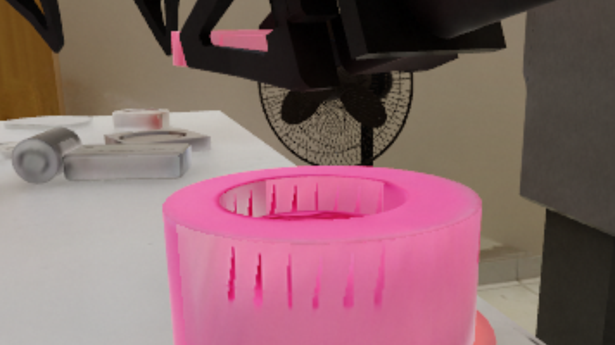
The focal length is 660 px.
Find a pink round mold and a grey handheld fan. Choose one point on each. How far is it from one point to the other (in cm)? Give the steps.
Pink round mold: pixel (389, 242), depth ≈ 12.5 cm
Grey handheld fan: pixel (99, 159), depth ≈ 48.7 cm
Gap in the image plane ≈ 18.7 cm
Depth gap = 48.7 - 12.5 = 36.2 cm
Straight-line distance = sqrt(gap in the image plane^2 + depth gap^2) = sqrt(18.7^2 + 36.2^2) = 40.7 cm
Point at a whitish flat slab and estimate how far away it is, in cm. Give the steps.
Pixel: (69, 119)
Edges: (3, 123), (92, 123)
Apparent span = 92 - 3 = 89 px
True span ≈ 10.2 cm
Distance = focal length * true span / apparent span = 660 * 10.2 / 89 = 75.6 cm
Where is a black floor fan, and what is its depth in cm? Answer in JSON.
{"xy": [370, 106], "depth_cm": 154.4}
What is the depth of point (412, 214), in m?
0.14
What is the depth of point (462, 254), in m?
0.14
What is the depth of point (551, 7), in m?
0.61
